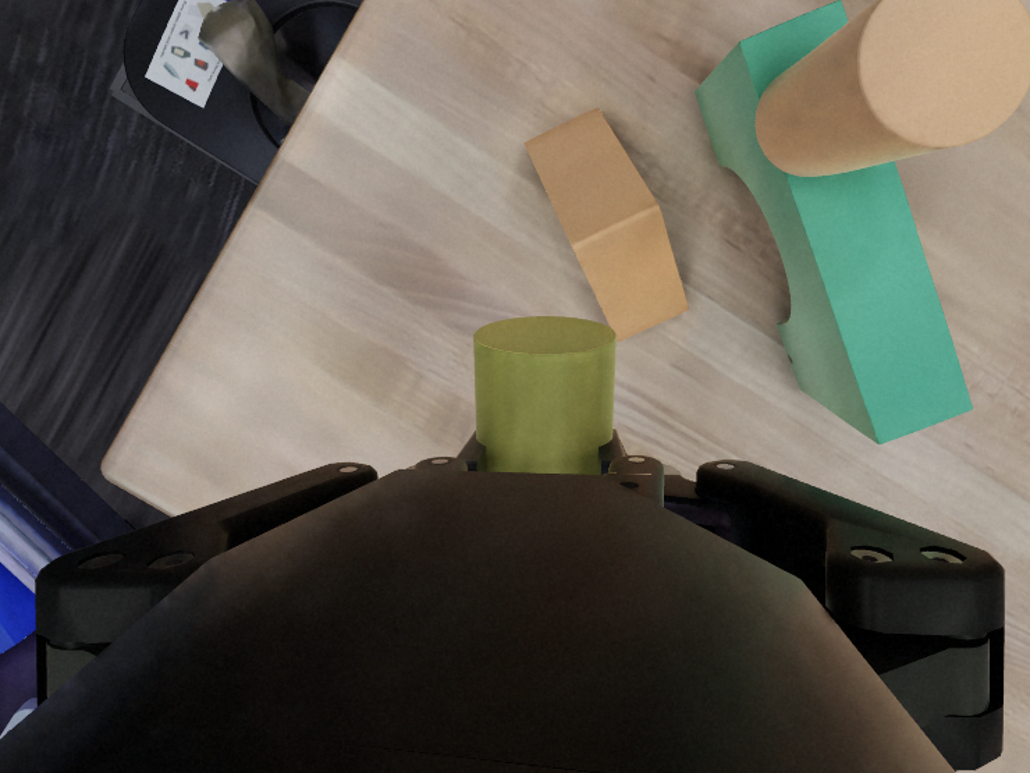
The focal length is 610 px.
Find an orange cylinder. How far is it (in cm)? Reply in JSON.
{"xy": [897, 53], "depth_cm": 13.0}
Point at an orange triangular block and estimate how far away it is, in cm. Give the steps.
Position in the image: (625, 293)
Endpoints: (565, 122), (661, 323)
Span in the image = sqrt((661 - 565)^2 + (323 - 122)^2) = 223 px
Actual span: about 10.2 cm
Distance = focal length * actual span / span in the image = 610 * 10.2 / 223 = 27.9 cm
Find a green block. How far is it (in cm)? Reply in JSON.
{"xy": [874, 336], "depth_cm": 21.5}
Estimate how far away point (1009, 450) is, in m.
0.298
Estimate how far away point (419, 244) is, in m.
0.287
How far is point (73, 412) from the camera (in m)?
1.303
